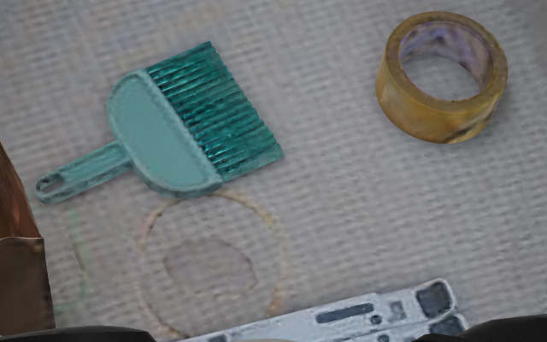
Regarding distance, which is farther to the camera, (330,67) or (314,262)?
(330,67)

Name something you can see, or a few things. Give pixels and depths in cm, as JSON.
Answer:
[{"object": "teal hand brush", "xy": [130, 106], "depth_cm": 157.2}, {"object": "yellow-brown tape roll", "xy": [408, 115], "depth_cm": 159.1}]

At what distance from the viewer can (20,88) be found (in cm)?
157.7

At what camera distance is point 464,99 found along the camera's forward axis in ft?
5.183

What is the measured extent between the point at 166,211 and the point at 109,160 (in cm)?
6.0

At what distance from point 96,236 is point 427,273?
25.8cm

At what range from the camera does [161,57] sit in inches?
63.49

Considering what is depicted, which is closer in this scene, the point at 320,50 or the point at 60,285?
the point at 60,285

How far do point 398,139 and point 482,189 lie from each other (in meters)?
0.078

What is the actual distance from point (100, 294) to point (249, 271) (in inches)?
4.56

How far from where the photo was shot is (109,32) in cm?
161.8

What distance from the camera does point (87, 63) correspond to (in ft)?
5.246

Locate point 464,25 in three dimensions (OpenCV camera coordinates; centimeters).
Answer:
(15.5, -11.8, 161.9)

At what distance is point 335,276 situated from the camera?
5.022 ft

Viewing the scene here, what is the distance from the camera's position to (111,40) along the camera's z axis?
1614 mm

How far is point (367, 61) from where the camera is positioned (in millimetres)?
1642

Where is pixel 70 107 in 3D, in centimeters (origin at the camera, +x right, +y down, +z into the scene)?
(-16.0, -5.0, 157.5)
